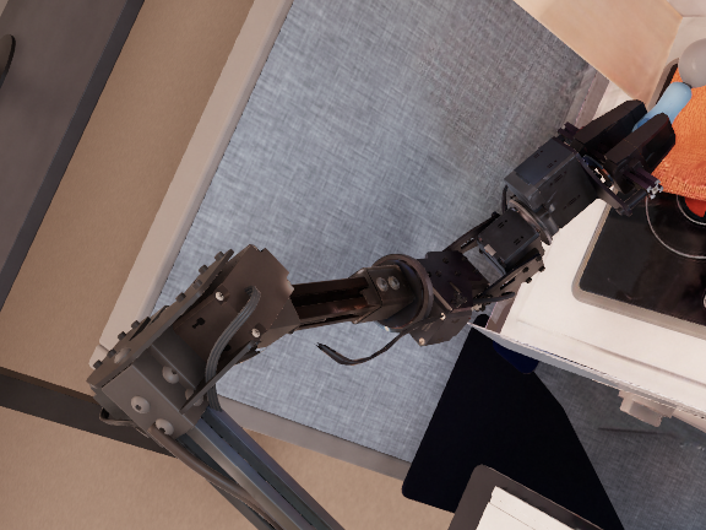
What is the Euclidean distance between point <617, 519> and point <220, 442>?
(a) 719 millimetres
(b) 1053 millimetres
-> (a)
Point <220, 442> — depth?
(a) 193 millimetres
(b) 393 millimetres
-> (b)
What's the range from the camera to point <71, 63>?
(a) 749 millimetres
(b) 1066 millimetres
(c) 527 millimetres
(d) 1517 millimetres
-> (d)
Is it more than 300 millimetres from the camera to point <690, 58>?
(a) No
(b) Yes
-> (b)
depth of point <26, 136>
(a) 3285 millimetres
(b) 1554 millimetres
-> (b)
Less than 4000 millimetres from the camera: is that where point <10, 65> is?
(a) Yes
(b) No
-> (a)
